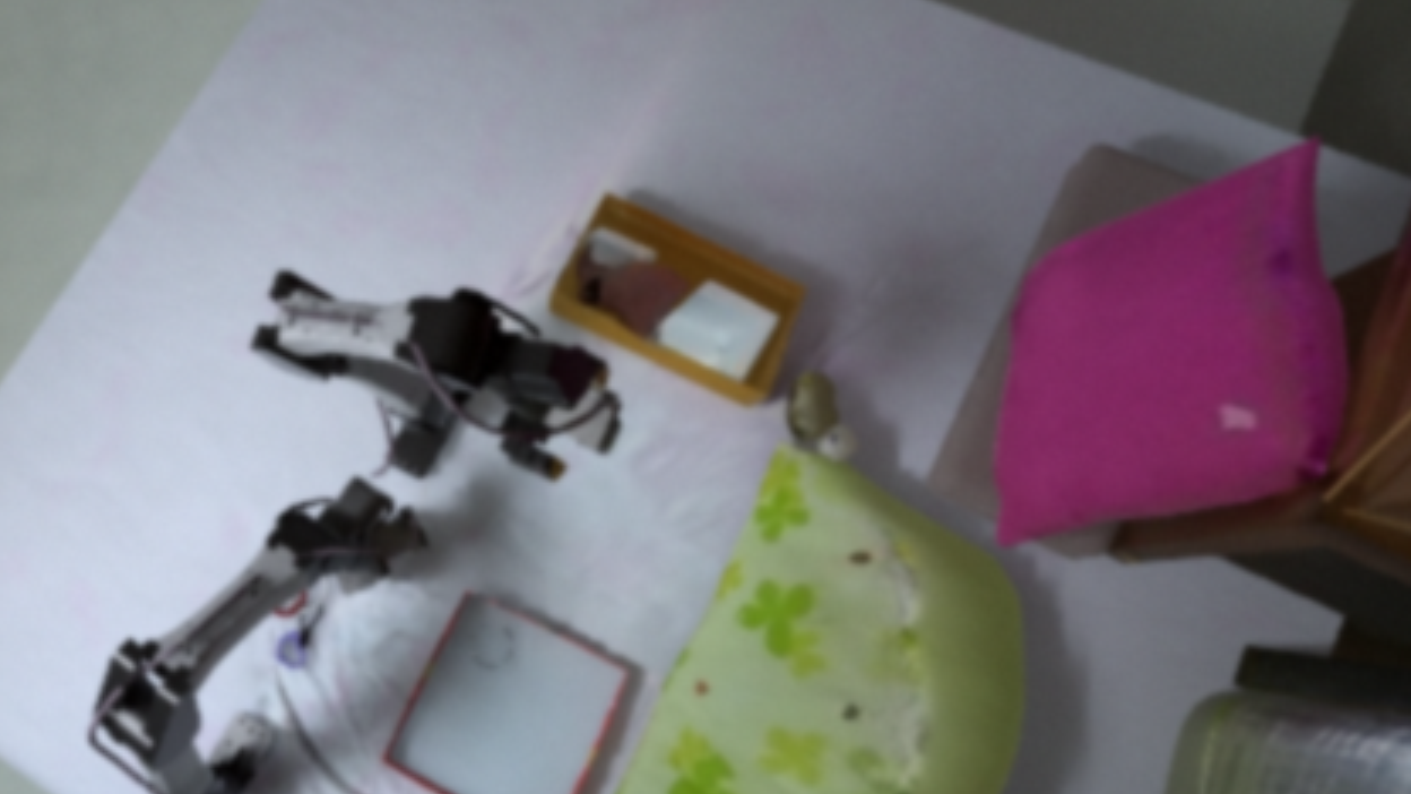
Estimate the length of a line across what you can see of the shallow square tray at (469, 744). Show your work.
Physical size: about 27.4 cm
Edges: (420, 677), (589, 762)
Size in the image = sqrt((589 - 420)^2 + (762 - 677)^2) = 189 px
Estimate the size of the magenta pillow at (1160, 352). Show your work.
Physical size: about 37.0 cm
Edges: (1134, 213), (1190, 512)
Size in the image = sqrt((1190 - 1134)^2 + (512 - 213)^2) = 304 px
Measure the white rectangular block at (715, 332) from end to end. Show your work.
Physical size: about 14.4 cm
Edges: (675, 312), (759, 354)
Size in the image = sqrt((759 - 675)^2 + (354 - 312)^2) = 94 px
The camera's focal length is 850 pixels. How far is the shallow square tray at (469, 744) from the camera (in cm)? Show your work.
Depth = focal length * physical size / size in the image = 850 * 27.4 / 189 = 123.2 cm
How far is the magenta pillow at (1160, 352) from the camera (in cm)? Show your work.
Depth = focal length * physical size / size in the image = 850 * 37.0 / 304 = 103.5 cm
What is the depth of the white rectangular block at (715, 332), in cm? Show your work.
Depth = focal length * physical size / size in the image = 850 * 14.4 / 94 = 130.2 cm
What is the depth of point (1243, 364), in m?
0.87
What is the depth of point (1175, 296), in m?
0.94
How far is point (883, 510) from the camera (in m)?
1.18
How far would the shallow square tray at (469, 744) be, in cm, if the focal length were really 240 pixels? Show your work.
Depth = focal length * physical size / size in the image = 240 * 27.4 / 189 = 34.8 cm
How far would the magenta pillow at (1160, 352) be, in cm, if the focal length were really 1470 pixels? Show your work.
Depth = focal length * physical size / size in the image = 1470 * 37.0 / 304 = 178.9 cm
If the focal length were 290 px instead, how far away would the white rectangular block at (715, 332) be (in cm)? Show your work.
Depth = focal length * physical size / size in the image = 290 * 14.4 / 94 = 44.4 cm
